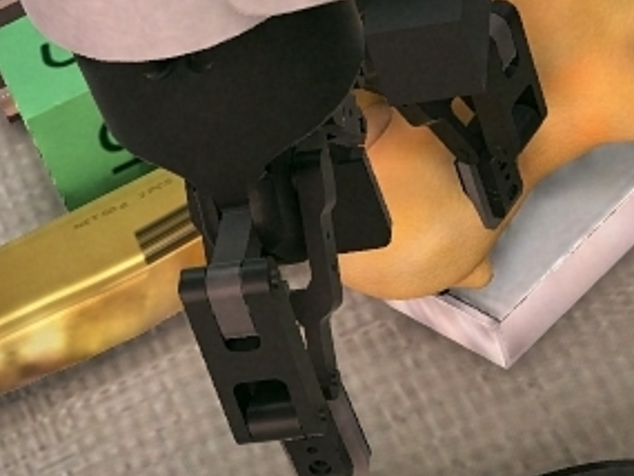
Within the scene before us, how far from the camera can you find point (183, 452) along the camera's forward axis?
119.9cm

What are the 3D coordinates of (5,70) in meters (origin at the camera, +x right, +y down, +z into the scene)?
(-0.132, -0.071, 1.291)

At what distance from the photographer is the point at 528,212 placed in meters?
1.201

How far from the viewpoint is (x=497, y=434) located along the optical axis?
115.9 cm

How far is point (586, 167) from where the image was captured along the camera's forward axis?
3.968 ft

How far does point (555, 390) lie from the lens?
1.167 metres

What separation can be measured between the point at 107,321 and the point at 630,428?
22.7cm

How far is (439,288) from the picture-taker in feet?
3.787

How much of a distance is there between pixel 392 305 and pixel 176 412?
0.097 m

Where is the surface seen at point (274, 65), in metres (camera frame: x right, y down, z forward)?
(-0.011, -0.044, 0.780)

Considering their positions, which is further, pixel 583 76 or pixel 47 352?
pixel 47 352

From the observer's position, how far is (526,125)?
1.100 metres

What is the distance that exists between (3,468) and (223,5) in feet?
1.647

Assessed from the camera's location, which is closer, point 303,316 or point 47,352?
point 303,316

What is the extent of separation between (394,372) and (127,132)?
1.350 ft

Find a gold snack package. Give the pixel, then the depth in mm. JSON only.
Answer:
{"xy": [83, 303], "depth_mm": 1230}

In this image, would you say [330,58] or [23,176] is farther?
[23,176]

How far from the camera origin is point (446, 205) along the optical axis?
1.130 metres
